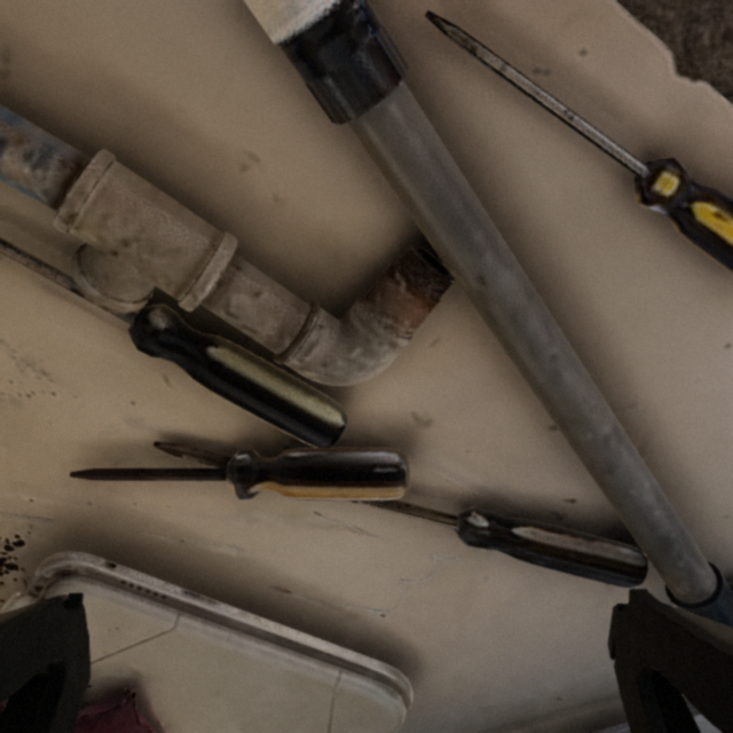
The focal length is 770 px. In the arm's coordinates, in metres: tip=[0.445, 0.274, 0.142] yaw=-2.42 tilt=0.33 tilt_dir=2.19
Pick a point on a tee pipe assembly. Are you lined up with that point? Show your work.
Tee pipe assembly: pixel (151, 239)
Spot straight below the gripper: (376, 204)
Error right in the picture: about -0.074 m
Error up in the picture: about 0.000 m
Picture right, in the arm's axes = (cos(yaw), sin(yaw)) = (cos(-2.42), sin(-2.42)) = (-0.751, -0.661)
Picture up, in the arm's axes = (-sin(yaw), cos(yaw)) = (0.661, -0.751)
Move = error right * picture right + error up * picture up = -0.074 * (-0.751, -0.661) + 0.000 * (0.661, -0.751) = (0.056, 0.049) m
New position = tip + move = (0.445, 0.274) + (0.056, 0.049) = (0.501, 0.323) m
Distance to move = sqrt(0.056^2 + 0.049^2) = 0.074 m
Lined up (within 0.02 m)? 0.074 >= 0.02, so no
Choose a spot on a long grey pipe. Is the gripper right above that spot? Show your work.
Long grey pipe: pixel (349, 91)
Spot straight below the gripper: (376, 204)
Error right in the picture: about -0.007 m
Error up in the picture: about 0.048 m
Picture right, in the arm's axes = (cos(yaw), sin(yaw)) = (cos(-2.42), sin(-2.42)) = (-0.751, -0.661)
Picture up, in the arm's axes = (-sin(yaw), cos(yaw)) = (0.661, -0.751)
Move = error right * picture right + error up * picture up = -0.007 * (-0.751, -0.661) + 0.048 * (0.661, -0.751) = (0.037, -0.031) m
New position = tip + move = (0.445, 0.274) + (0.037, -0.031) = (0.482, 0.243) m
Distance to move = sqrt(0.037^2 + (-0.031)^2) = 0.048 m
Lined up (within 0.02 m)? 0.048 >= 0.02, so no
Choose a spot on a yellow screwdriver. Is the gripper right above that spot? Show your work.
Yellow screwdriver: pixel (706, 209)
Spot straight below the gripper: (376, 204)
Error right in the picture: about 0.110 m
Error up in the picture: about 0.007 m
Picture right, in the arm's axes = (cos(yaw), sin(yaw)) = (cos(-2.42), sin(-2.42)) = (-0.751, -0.661)
Picture up, in the arm's axes = (-sin(yaw), cos(yaw)) = (0.661, -0.751)
Move = error right * picture right + error up * picture up = 0.110 * (-0.751, -0.661) + 0.007 * (0.661, -0.751) = (-0.078, -0.078) m
New position = tip + move = (0.445, 0.274) + (-0.078, -0.078) = (0.367, 0.196) m
Distance to move = sqrt((-0.078)^2 + (-0.078)^2) = 0.110 m
Lined up (within 0.02 m)? 0.110 >= 0.02, so no
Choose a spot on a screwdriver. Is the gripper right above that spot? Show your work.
Screwdriver: pixel (286, 403)
Spot straight below the gripper: (376, 204)
Error right in the picture: about -0.035 m
Error up in the picture: about -0.077 m
Picture right, in the arm's axes = (cos(yaw), sin(yaw)) = (cos(-2.42), sin(-2.42)) = (-0.751, -0.661)
Picture up, in the arm's axes = (-sin(yaw), cos(yaw)) = (0.661, -0.751)
Move = error right * picture right + error up * picture up = -0.035 * (-0.751, -0.661) + (-0.077) * (0.661, -0.751) = (-0.025, 0.081) m
New position = tip + move = (0.445, 0.274) + (-0.025, 0.081) = (0.420, 0.355) m
Distance to move = sqrt((-0.025)^2 + 0.081^2) = 0.085 m
Lined up (within 0.02 m)? 0.085 >= 0.02, so no
